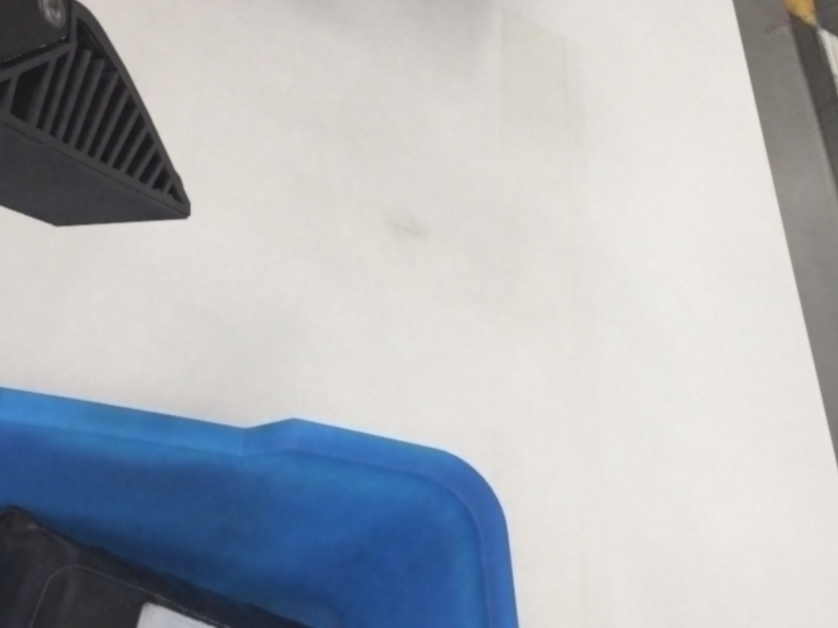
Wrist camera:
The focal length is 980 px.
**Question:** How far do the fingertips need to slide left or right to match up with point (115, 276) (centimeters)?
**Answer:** 10.8cm to the left.

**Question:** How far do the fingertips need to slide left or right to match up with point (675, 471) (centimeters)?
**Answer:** 11.4cm to the right.

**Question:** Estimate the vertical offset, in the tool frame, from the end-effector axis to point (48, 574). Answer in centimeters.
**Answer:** 3.5cm down.

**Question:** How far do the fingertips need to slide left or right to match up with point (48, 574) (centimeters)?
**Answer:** 7.2cm to the left.

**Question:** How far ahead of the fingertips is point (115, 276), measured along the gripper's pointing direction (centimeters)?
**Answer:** Around 17.7cm.

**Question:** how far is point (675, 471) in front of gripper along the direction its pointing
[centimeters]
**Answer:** Around 31.0cm.

